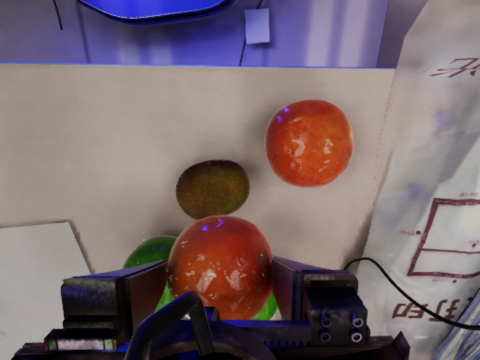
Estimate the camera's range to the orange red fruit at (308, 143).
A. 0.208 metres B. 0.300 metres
A.
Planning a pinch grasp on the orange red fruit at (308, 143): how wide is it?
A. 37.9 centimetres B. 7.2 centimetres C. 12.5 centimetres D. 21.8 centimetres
B.
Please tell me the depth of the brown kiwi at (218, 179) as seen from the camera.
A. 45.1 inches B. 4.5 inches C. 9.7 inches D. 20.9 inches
C.
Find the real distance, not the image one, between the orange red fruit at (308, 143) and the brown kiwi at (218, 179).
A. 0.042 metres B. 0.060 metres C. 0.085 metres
C.
